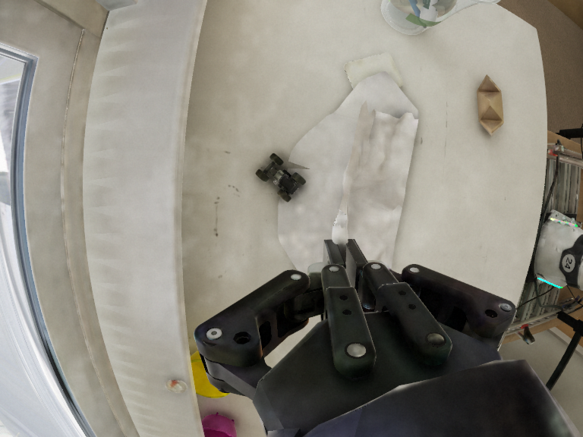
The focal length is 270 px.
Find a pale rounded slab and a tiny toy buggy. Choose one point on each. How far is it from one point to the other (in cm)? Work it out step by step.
Pale rounded slab: at (362, 72), depth ≈ 21.7 cm
Tiny toy buggy: at (288, 183), depth ≈ 22.4 cm
Gap across the image ≈ 12.5 cm
Depth gap = 22.4 − 21.7 = 0.7 cm
Distance = √(gap across the image² + depth gap²) = √(12.5² + 0.7²) = 12.5 cm
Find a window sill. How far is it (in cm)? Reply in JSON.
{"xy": [119, 155], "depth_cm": 15.7}
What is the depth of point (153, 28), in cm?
14.1
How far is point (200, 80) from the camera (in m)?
0.217
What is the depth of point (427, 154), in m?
0.235
